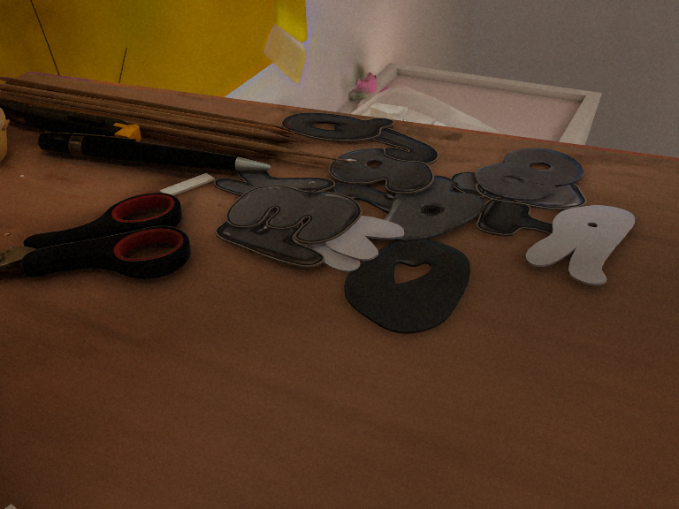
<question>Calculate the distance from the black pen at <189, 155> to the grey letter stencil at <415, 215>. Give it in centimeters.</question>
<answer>13.6 cm.</answer>
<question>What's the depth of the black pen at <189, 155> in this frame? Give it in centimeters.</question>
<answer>43.2 cm.</answer>
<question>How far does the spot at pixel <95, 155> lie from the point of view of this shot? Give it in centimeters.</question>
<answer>44.9 cm.</answer>
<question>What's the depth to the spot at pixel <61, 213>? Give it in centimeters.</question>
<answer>40.2 cm.</answer>
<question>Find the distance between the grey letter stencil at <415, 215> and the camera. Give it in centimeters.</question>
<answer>38.5 cm.</answer>
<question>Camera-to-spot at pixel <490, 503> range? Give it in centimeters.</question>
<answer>24.2 cm.</answer>
